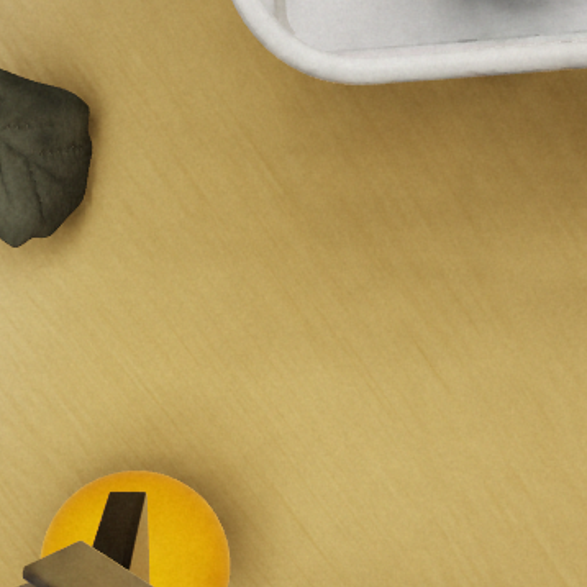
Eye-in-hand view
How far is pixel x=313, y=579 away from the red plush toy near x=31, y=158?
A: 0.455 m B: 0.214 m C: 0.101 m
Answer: B: 0.214 m
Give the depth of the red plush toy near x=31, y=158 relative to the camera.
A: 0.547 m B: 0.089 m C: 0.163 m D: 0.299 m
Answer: D: 0.299 m
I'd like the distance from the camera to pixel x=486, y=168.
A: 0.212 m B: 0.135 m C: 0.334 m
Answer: C: 0.334 m
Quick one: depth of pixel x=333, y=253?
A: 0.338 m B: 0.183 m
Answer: A: 0.338 m
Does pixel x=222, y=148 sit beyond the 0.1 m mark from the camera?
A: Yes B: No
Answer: A: Yes
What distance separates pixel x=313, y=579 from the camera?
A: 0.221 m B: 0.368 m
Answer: B: 0.368 m
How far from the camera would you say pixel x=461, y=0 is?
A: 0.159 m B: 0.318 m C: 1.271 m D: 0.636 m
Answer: B: 0.318 m
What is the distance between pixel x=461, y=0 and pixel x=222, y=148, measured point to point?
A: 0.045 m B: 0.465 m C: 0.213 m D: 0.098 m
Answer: D: 0.098 m
